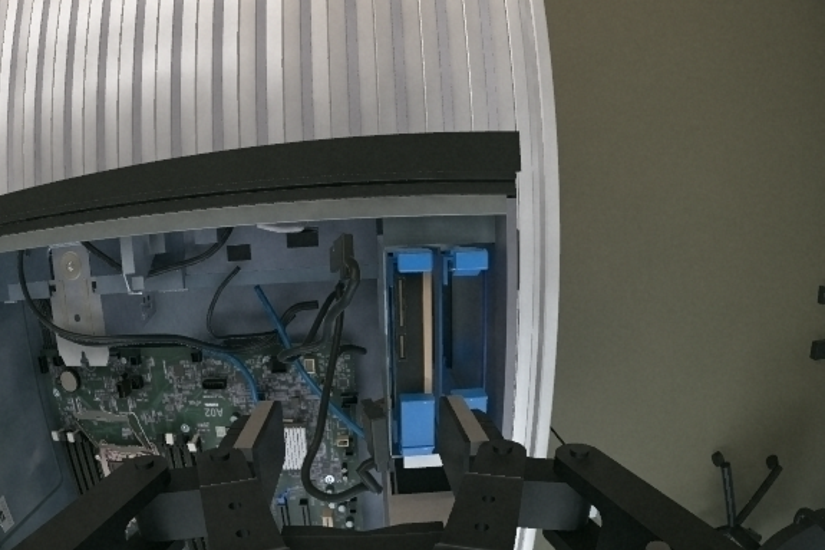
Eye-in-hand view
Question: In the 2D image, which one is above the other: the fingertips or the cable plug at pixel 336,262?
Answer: the cable plug at pixel 336,262

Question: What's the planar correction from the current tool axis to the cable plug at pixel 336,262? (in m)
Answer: left 0.010, up 0.049

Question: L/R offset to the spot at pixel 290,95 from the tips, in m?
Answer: left 0.058

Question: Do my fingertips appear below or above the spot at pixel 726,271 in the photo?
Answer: below

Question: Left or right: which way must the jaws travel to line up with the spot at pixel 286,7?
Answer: left

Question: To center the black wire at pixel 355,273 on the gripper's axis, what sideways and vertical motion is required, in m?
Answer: left 0.002, up 0.046

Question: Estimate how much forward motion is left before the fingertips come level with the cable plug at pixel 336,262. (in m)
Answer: 0.059

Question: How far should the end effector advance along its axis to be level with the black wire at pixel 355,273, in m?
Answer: 0.042

